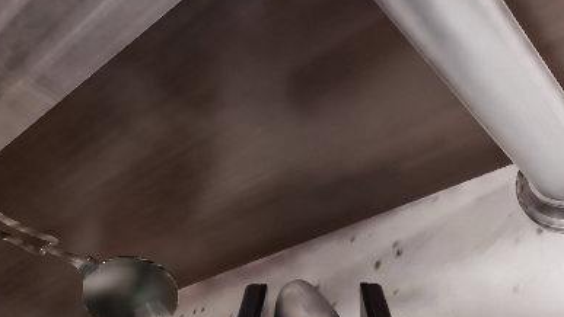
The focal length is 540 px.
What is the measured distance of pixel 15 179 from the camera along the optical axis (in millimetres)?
270

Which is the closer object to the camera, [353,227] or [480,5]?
[480,5]

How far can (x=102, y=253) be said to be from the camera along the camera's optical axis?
0.321 m

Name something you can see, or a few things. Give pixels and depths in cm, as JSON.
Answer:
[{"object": "hanging silver utensil", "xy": [120, 290], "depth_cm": 22.7}]

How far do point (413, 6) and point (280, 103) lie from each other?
0.085 metres

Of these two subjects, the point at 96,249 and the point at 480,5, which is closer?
the point at 480,5

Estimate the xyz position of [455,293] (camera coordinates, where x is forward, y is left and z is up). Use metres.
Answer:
(0.210, -0.068, -0.053)

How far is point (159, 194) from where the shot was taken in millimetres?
267

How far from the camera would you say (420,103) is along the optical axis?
0.662 ft

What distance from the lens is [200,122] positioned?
0.223 m

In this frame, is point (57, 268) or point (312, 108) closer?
point (312, 108)

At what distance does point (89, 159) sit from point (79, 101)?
39 mm

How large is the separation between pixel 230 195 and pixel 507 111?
143 millimetres

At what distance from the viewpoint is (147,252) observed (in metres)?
0.315

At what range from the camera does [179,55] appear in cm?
19.6

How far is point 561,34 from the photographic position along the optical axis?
17.1cm

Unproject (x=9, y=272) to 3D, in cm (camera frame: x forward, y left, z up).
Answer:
(35.4, 17.4, -7.3)

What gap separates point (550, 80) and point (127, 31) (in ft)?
0.419
